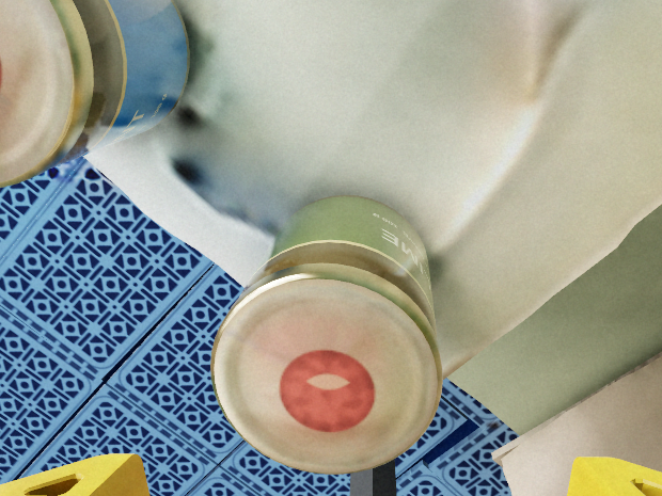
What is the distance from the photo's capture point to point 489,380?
1.206ft

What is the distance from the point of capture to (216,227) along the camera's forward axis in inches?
7.31

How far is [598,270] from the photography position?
329mm

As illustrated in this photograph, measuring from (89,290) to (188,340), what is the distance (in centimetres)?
21.9

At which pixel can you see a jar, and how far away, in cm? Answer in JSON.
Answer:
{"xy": [363, 395], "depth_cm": 12.5}

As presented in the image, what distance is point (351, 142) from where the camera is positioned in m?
0.17

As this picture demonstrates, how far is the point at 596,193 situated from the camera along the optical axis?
169 millimetres

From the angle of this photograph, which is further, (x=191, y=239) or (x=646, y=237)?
(x=646, y=237)

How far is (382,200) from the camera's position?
177mm

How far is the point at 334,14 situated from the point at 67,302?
3.940 feet

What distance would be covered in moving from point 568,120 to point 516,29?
2.9cm

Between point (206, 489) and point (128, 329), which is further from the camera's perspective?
point (206, 489)

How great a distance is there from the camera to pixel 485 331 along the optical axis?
0.617ft

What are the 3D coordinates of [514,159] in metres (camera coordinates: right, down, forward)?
(0.052, -0.025, 0.168)

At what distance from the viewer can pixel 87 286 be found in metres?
1.21

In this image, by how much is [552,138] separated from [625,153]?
0.068 ft

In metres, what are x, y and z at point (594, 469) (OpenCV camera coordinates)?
(0.035, 0.030, 0.080)
